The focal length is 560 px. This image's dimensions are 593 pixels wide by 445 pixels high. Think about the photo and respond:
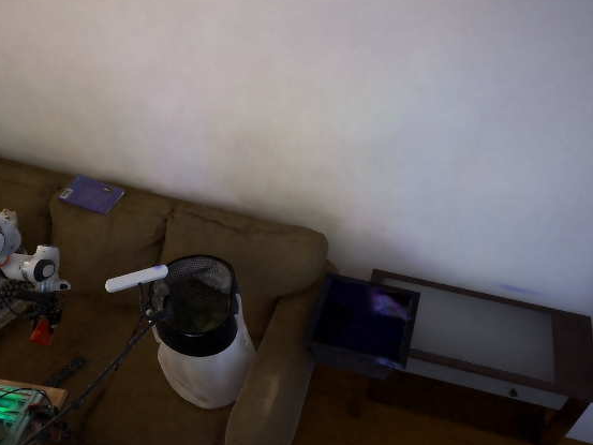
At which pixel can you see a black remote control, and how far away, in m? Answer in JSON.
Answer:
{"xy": [65, 369], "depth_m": 2.228}

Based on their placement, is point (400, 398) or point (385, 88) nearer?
point (385, 88)

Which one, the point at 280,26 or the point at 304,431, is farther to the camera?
the point at 304,431

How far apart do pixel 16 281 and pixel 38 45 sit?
38.25 inches

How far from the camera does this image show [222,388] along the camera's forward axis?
2.06 metres

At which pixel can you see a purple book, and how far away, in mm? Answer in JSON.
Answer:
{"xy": [74, 194], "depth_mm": 2435}

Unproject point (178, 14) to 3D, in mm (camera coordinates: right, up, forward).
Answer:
(-405, 715, 1942)

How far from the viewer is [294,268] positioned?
2192 millimetres

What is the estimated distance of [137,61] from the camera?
211.9 cm

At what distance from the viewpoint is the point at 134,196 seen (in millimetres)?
2453

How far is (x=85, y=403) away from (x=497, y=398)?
1.77m

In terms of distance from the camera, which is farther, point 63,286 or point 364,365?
point 63,286

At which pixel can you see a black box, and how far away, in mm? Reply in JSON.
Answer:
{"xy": [361, 364], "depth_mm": 2034}

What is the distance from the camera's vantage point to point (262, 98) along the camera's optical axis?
6.815 feet

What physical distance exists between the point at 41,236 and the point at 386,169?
5.030ft

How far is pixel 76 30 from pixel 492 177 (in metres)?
1.62

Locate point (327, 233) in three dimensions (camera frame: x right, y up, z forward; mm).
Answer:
(137, -47, 2451)

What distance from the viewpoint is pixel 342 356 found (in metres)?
2.02

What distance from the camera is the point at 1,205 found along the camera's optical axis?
96.44 inches

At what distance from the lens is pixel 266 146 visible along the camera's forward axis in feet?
7.29
